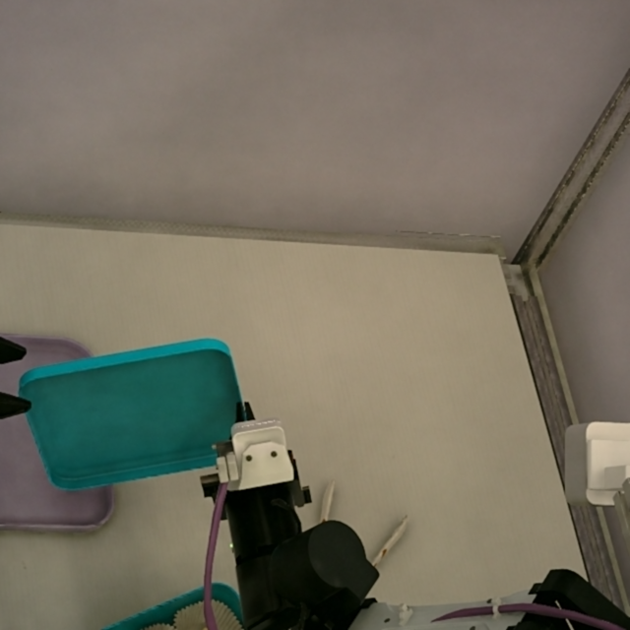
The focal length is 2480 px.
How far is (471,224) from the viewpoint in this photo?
8.887 ft

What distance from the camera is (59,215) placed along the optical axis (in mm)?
2569

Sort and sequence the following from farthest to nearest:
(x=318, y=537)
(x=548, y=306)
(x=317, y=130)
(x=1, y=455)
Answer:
(x=548, y=306) → (x=317, y=130) → (x=1, y=455) → (x=318, y=537)

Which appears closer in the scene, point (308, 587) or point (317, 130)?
point (308, 587)

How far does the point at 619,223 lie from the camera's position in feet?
8.520

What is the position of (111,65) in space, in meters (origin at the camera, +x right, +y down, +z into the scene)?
(-0.197, -0.241, 2.395)

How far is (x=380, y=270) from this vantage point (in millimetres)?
2630

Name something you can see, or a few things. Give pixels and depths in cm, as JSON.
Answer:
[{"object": "teal tray", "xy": [149, 392], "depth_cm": 213.0}]

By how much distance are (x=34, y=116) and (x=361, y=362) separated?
0.420 meters

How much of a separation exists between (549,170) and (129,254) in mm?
466

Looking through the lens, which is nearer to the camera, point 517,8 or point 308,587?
point 308,587

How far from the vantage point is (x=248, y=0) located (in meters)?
2.354

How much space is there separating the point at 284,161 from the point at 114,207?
184 mm

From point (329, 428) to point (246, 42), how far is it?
0.394 meters

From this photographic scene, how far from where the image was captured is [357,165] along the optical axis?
2.589m

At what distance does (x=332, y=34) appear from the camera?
2.415m

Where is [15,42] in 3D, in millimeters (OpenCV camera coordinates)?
(-284, -258, 2346)

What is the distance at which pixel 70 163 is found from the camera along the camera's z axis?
250.5 centimetres
